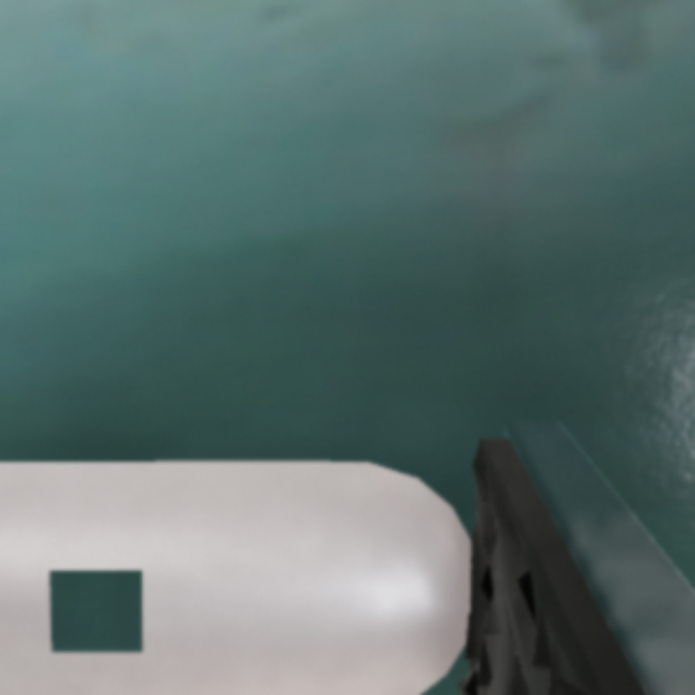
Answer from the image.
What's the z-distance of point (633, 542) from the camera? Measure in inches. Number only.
3.5

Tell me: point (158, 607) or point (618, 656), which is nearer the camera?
point (618, 656)

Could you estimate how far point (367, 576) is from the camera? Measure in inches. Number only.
4.1

